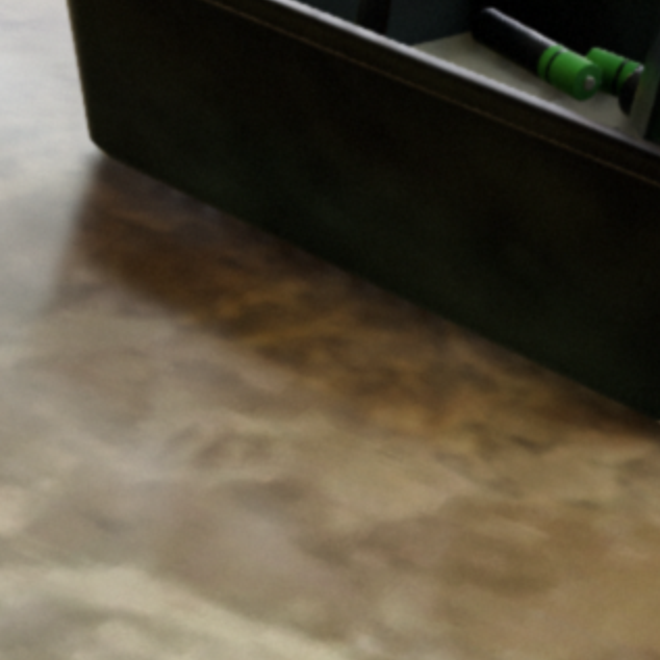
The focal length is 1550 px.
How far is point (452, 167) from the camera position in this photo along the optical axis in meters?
0.28

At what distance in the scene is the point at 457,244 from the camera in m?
0.29

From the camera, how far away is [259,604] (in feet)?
0.70

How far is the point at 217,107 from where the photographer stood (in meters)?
0.31

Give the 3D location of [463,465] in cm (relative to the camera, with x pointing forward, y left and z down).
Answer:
(25.5, -2.2, 2.2)

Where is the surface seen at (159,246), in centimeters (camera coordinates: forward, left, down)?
(31.0, 3.3, -1.6)

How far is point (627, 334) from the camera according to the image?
27.0 centimetres

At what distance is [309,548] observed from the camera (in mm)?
228

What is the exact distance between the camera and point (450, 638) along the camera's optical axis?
0.702 ft

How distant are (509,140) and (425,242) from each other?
32 mm

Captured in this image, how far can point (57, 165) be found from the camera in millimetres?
337

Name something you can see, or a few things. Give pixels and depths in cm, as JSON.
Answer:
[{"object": "battery", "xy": [506, 32], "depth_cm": 42.4}]
